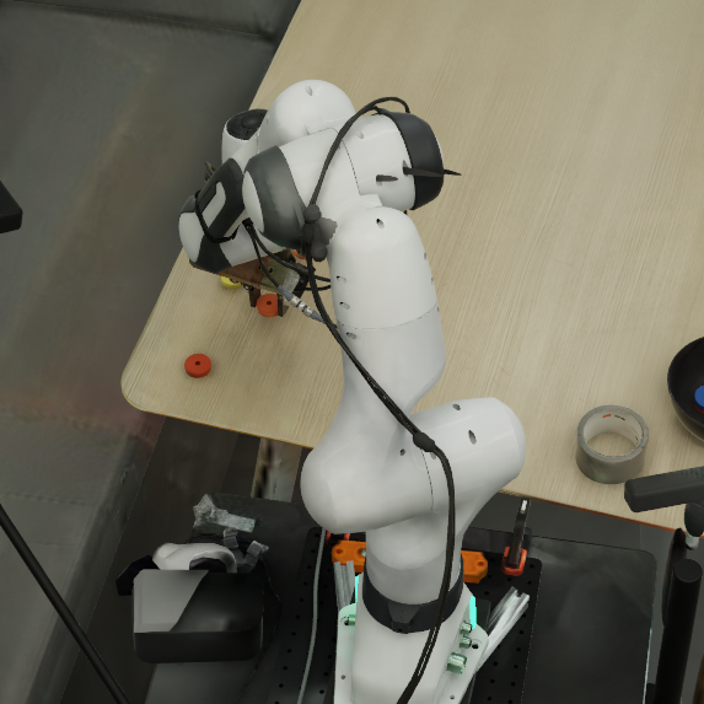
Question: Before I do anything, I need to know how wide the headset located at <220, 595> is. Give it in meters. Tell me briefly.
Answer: 0.16 m wide.

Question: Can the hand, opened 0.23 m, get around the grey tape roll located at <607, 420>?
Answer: yes

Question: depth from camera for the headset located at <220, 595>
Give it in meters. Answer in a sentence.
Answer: The headset located at <220, 595> sits about 2.61 m away.

